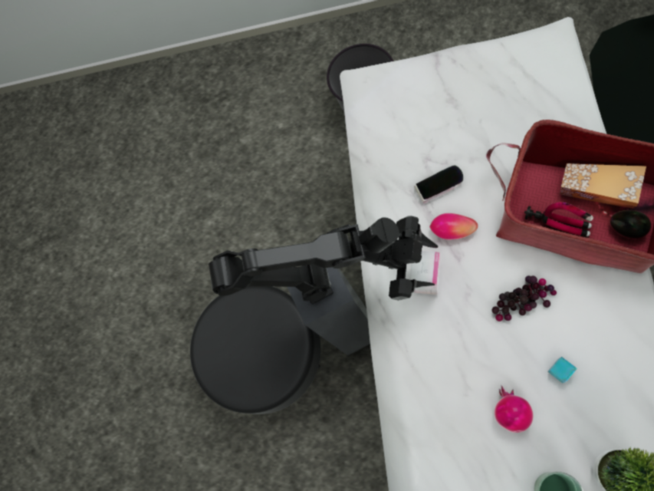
the orange patterned box at column 593, row 176 camera range: 1.48 m
the spot at column 553, row 440 depth estimate: 1.40 m
the spot at column 144, row 260 depth (from camera): 2.52 m
lens-to-dark avocado at column 637, row 228 distance: 1.43 m
distance camera to the spot at column 132, row 235: 2.57 m
nearest to cam (the spot at column 396, row 377|the potted plant at column 615, row 473): The potted plant at column 615, row 473
depth of the pink round fruit at column 514, row 420: 1.35 m
